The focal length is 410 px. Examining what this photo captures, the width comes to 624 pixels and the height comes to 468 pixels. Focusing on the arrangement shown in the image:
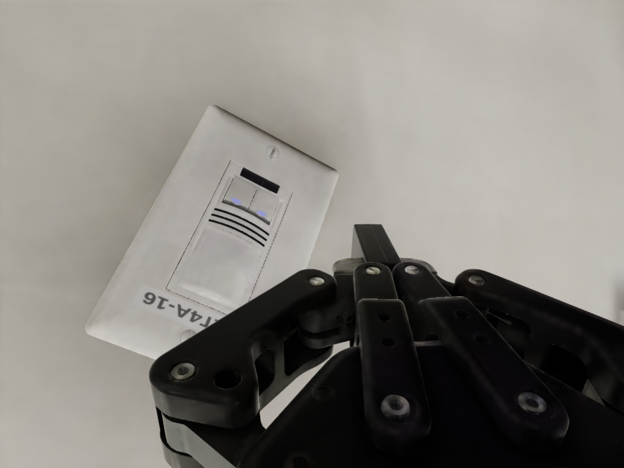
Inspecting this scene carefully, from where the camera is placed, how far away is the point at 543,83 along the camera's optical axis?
321 mm

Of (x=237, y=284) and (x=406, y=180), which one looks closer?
(x=237, y=284)

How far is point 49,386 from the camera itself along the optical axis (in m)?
0.149

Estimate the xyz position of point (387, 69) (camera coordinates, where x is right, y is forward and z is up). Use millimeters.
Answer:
(49, 262, 106)

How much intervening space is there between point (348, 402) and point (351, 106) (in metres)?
0.194

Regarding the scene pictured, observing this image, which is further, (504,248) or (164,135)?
(504,248)

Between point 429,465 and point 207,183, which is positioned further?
point 207,183

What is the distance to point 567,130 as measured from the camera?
31.5cm

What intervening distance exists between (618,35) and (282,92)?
371 millimetres

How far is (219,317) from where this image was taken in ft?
0.567

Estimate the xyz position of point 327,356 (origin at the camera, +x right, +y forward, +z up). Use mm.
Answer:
(5, 128, -39)

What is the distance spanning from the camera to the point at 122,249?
172 millimetres

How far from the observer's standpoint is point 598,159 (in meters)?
0.319

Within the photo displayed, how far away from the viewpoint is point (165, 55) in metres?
0.206

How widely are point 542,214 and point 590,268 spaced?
0.165ft

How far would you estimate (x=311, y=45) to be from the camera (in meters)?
0.244

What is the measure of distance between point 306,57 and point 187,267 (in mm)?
145

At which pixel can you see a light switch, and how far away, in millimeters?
(173, 281), 170 millimeters
